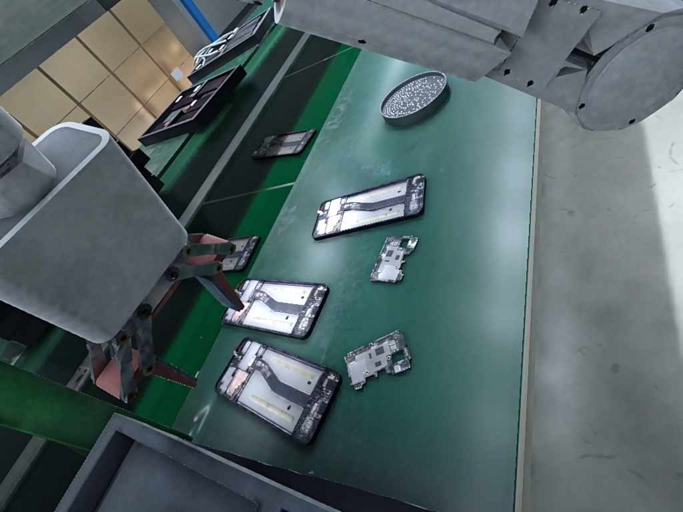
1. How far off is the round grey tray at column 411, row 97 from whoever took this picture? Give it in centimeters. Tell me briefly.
63.3 cm.
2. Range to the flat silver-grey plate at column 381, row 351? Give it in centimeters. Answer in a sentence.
I'd say 38.0 cm.
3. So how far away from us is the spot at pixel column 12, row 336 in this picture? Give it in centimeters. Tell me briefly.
Close to 82.6 cm.
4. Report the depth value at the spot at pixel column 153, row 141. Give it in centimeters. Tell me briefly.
Close to 138.8 cm.
